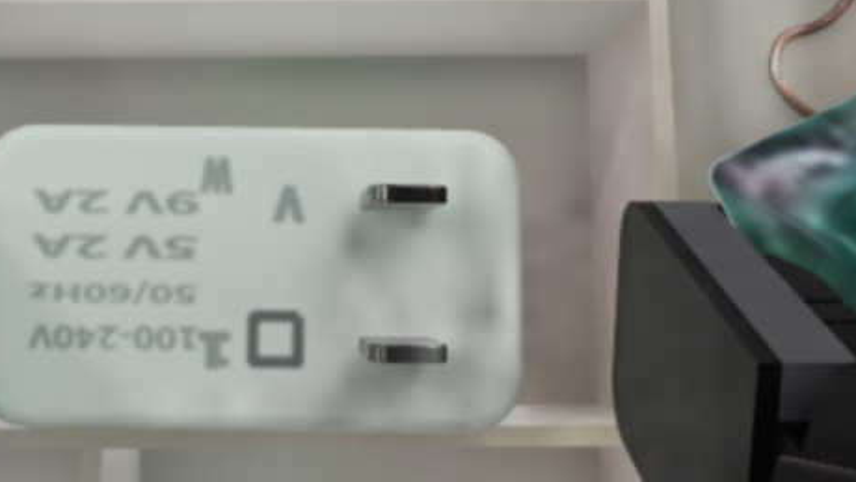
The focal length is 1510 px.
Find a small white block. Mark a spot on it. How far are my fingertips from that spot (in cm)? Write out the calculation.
Where the fingertips would meet: pixel (283, 313), depth: about 13.4 cm
Small white block: pixel (380, 241), depth: about 13.5 cm
Ahead = object depth - fingertip depth = 13.5 - 13.4 = 0.1 cm
Right of the fingertips: about 0.9 cm
Down from the fingertips: about -0.6 cm
Straight-line distance = sqrt(ahead^2 + right^2 + down^2) = sqrt(0.1^2 + 0.9^2 + (-0.6)^2) = 1.1 cm
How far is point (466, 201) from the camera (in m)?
0.136
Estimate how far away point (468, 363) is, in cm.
13.4
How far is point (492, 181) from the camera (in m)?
0.136
